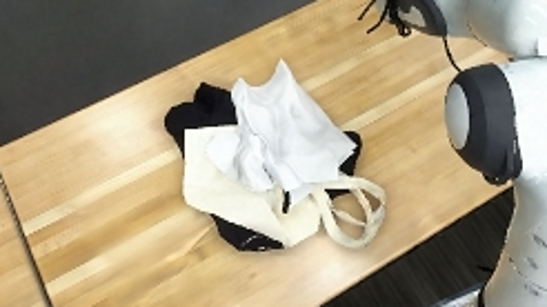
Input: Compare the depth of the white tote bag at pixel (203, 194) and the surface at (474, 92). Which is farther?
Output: The white tote bag at pixel (203, 194).
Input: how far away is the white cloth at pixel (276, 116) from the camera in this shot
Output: Approx. 45.5 inches.
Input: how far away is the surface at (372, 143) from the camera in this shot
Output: Approx. 47.7 inches.
